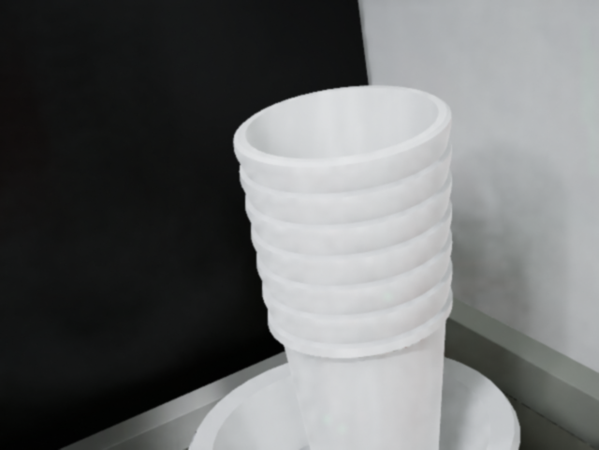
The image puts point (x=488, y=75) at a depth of 636 millimetres.
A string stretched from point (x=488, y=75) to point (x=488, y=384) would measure 156 millimetres.
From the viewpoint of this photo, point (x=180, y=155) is 677 millimetres away.
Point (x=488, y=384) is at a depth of 607 millimetres.
